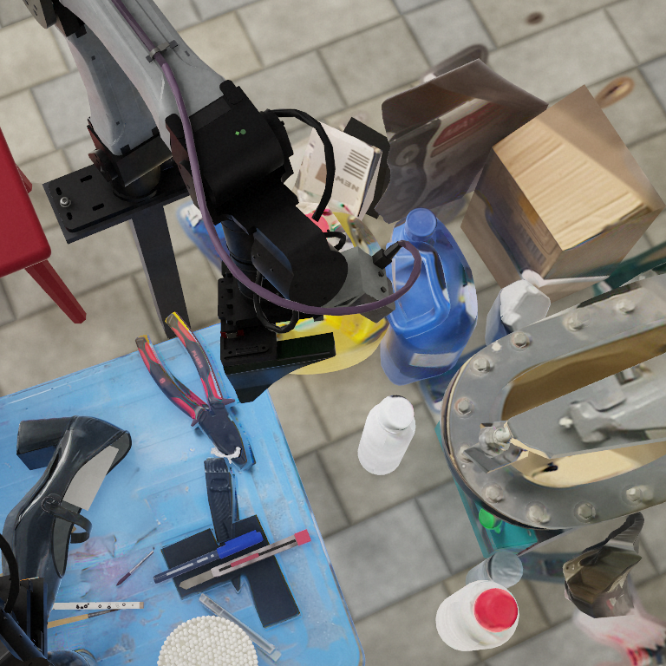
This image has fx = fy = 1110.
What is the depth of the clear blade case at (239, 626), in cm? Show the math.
Actual span ≈ 9.6 cm
Edge pixels: (200, 597), (272, 650)
Apparent span = √((272 - 200)² + (650 - 597)²) = 89 px
Depth = focal length · actual span / apparent span = 1110 · 9.6 / 89 = 119.7 cm
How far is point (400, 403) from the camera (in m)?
1.53
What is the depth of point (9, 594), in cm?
84.8
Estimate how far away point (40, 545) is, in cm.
113.3
